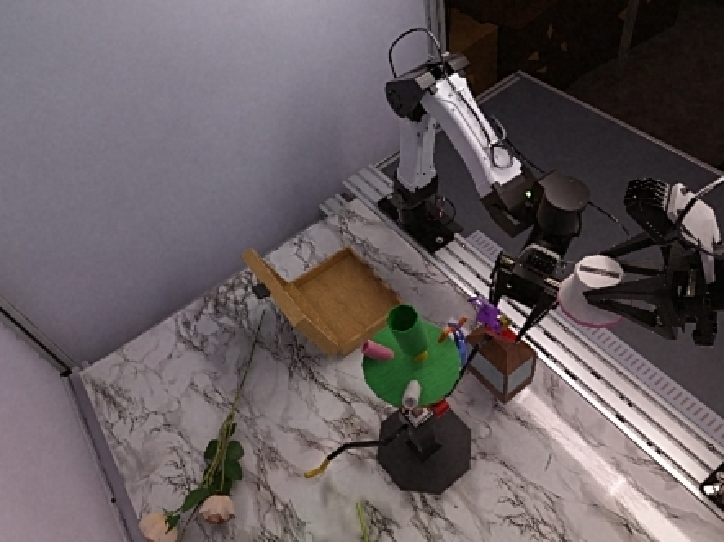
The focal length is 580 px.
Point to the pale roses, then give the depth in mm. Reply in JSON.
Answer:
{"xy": [216, 506], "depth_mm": 891}

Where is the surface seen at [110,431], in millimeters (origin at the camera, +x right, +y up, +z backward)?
(-468, -299, -1067)

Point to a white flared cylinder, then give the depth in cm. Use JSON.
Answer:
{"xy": [571, 289], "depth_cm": 57.2}

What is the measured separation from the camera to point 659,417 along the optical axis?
0.928 m

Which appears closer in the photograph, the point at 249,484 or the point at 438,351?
the point at 438,351

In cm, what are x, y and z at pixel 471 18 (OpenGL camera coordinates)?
(41.6, 96.0, -217.7)

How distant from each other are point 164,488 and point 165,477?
19 mm

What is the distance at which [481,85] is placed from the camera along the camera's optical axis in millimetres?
2247

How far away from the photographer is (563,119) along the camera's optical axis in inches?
54.38

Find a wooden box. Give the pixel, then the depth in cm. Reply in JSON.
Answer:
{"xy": [348, 312], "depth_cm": 113.4}

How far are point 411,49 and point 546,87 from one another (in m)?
0.415

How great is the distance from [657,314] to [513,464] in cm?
48.8

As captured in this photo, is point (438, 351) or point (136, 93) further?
point (136, 93)

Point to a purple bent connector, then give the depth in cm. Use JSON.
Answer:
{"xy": [491, 310], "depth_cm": 71.6}

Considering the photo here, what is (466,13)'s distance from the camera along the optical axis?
7.212ft

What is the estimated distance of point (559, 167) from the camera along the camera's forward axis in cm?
129.2

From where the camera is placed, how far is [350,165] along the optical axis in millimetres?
1373

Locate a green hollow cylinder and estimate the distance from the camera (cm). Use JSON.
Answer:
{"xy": [399, 322], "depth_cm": 68.3}

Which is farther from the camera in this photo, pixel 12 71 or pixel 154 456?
pixel 154 456

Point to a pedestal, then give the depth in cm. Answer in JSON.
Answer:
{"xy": [430, 475], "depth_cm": 91.8}

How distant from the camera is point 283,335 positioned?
1.136m

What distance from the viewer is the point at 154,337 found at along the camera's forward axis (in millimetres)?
1186

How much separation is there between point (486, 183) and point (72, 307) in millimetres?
846
